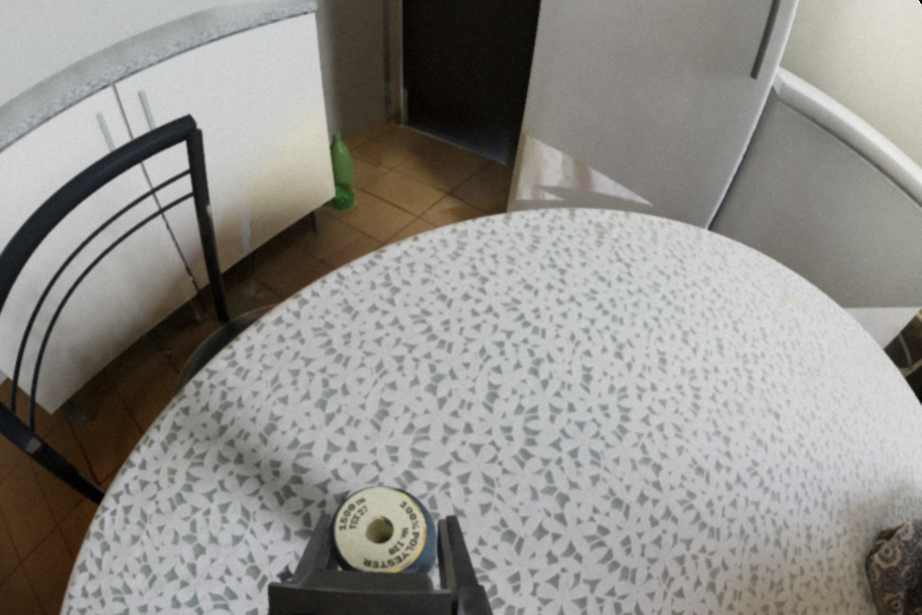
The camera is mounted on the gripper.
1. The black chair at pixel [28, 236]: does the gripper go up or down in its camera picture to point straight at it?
The answer is up.
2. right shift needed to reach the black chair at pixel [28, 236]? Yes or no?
No.
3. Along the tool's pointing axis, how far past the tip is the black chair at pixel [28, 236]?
About 16.5 centimeters along the axis.
